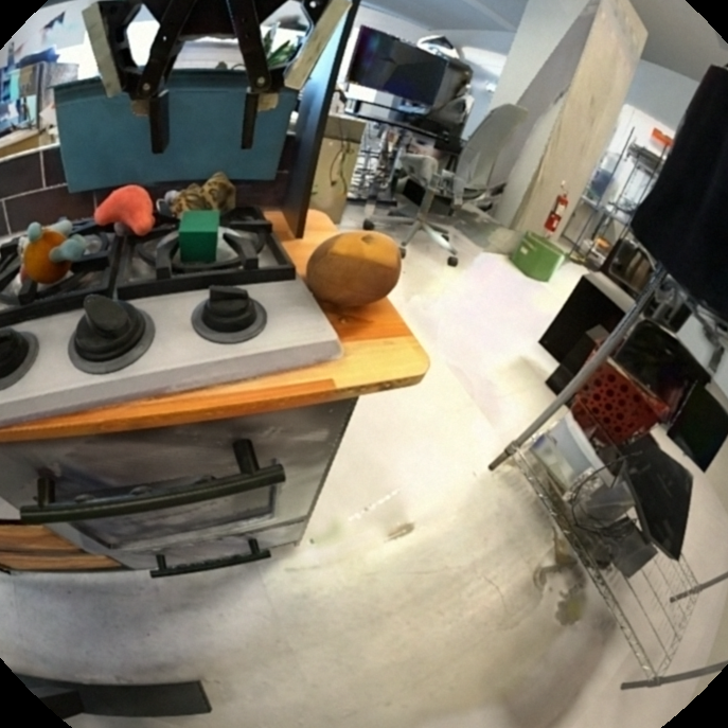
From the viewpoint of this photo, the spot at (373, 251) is 8.8in away.
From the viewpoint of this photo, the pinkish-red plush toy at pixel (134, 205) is 7.2in away.
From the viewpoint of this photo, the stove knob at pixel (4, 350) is 4.2in away.
